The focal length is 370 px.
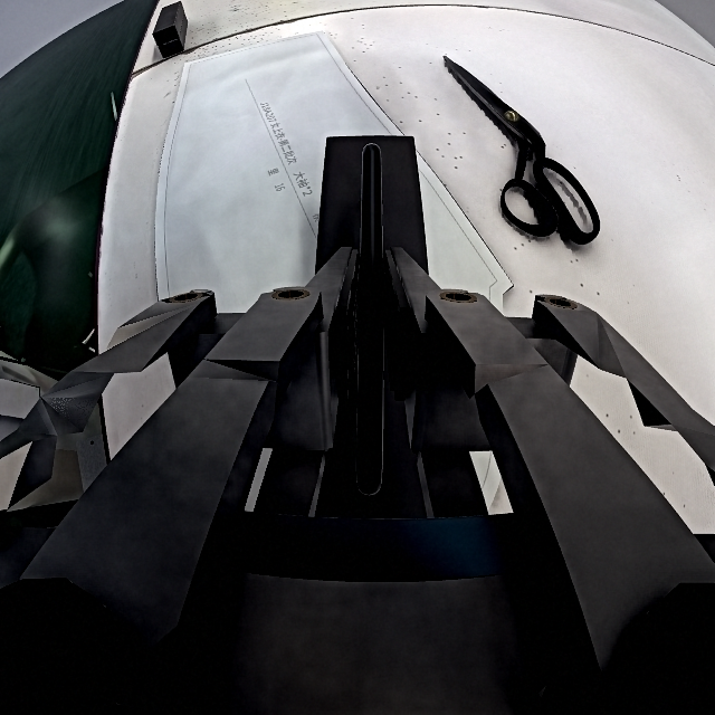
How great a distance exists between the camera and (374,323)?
0.113 m

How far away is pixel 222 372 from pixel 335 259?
0.081 m

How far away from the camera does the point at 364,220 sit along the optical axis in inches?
4.94

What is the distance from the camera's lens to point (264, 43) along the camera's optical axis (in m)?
0.359

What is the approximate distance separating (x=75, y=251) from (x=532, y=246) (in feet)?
5.833

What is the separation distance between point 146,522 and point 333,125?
1.186ft

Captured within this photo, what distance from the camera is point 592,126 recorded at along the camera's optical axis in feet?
1.012

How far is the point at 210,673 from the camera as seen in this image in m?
0.013

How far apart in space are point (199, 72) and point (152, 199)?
0.229 m

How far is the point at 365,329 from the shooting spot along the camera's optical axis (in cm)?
11.3

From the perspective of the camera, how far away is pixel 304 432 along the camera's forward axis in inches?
2.42

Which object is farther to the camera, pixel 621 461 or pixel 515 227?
pixel 515 227

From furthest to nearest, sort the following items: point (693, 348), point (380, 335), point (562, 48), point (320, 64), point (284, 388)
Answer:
point (562, 48) → point (320, 64) → point (693, 348) → point (380, 335) → point (284, 388)

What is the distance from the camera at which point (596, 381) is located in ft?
0.758

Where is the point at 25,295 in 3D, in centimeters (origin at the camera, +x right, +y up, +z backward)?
(-157.9, 29.5, -123.3)

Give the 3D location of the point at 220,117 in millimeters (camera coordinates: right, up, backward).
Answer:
(-143, 251, -311)

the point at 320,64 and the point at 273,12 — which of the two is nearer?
the point at 320,64
